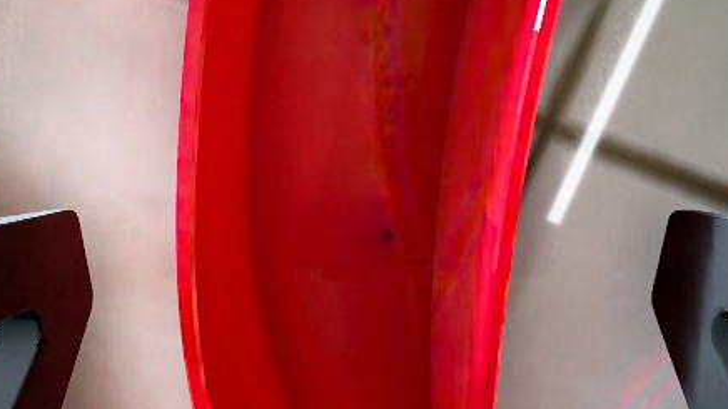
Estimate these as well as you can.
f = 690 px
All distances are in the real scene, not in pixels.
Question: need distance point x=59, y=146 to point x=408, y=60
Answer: Roughly 5.8 cm.

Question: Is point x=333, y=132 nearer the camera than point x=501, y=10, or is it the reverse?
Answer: Point x=501, y=10.

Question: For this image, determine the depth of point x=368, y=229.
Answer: Roughly 11.4 cm.

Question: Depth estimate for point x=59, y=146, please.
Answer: Roughly 11.2 cm.

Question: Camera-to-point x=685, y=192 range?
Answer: Roughly 11.7 cm.

